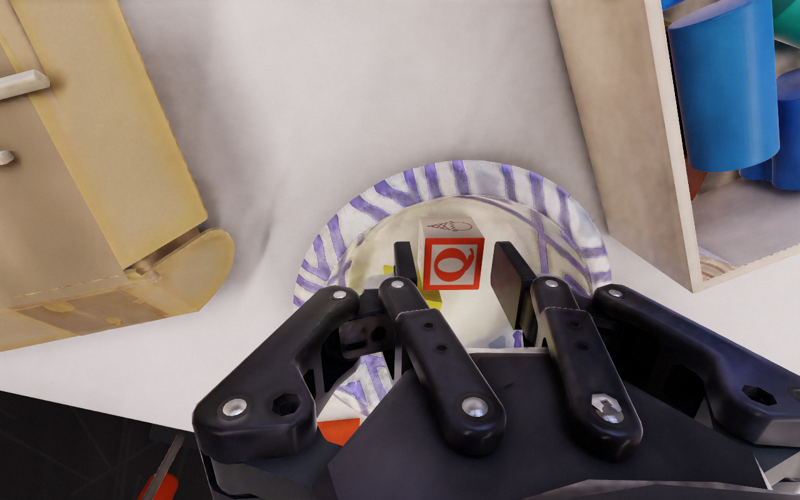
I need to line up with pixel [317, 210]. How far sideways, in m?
0.063 m left

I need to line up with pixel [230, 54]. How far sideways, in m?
0.093 m left

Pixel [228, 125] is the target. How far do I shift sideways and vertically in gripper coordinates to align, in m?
0.099 m left and 0.054 m up

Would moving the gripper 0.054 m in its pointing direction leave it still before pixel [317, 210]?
no

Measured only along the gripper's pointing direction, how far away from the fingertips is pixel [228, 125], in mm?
34 mm

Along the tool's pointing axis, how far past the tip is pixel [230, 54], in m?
0.034 m

